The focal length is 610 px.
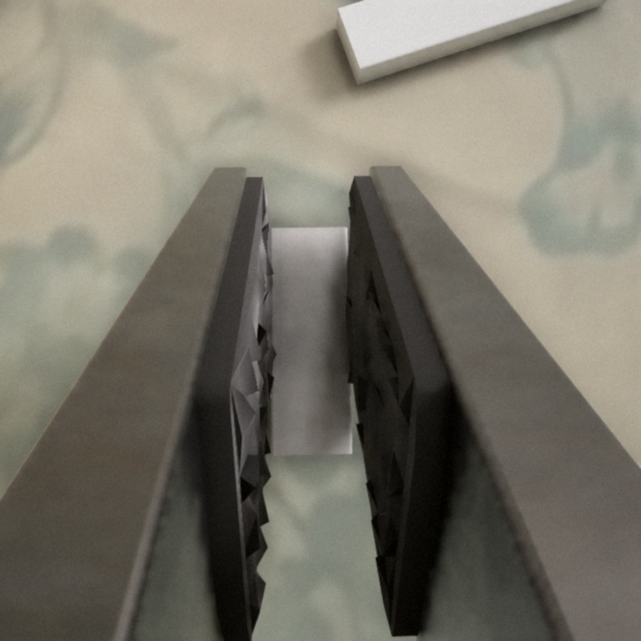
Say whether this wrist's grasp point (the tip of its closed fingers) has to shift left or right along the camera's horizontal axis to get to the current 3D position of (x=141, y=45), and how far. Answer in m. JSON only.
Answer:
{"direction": "left", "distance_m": 0.027}

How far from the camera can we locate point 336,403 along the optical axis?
0.079 meters

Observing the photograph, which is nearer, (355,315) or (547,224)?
(355,315)

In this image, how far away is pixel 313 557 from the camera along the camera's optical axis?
0.090m

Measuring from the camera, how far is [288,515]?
9.0 centimetres

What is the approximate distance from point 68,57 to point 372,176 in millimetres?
58

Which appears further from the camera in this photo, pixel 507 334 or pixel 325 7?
pixel 325 7

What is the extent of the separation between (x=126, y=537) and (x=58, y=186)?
0.270 ft

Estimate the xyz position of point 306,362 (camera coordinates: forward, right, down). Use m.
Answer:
(0.079, -0.002, 0.005)

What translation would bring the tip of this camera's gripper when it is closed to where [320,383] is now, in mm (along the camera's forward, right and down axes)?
(0, 2, 15)

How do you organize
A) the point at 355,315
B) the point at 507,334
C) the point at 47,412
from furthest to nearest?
the point at 47,412 → the point at 355,315 → the point at 507,334

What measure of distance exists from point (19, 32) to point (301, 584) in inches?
3.77

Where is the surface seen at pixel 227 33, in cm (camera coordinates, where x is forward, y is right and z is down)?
(9.7, -1.5, -4.6)

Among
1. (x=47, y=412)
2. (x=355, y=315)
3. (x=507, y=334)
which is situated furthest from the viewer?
(x=47, y=412)

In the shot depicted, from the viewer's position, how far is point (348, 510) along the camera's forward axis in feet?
0.297

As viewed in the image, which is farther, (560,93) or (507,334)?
(560,93)

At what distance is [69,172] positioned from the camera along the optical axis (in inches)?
3.71

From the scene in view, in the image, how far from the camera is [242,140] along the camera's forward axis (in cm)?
9.5

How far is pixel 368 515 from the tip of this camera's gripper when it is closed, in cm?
3.9

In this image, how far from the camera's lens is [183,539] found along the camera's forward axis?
3.0 centimetres

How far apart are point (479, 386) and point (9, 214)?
8.5 cm

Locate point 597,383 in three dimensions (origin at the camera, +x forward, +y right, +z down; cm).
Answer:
(9.3, 4.2, 1.0)

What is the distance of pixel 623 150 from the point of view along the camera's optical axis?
3.82 inches

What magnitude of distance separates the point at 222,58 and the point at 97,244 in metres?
0.035

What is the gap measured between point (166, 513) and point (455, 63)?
9.1 cm

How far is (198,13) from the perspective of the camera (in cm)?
9.7

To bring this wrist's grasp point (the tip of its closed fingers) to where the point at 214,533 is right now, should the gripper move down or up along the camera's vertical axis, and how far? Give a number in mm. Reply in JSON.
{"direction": "down", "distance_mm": 21}
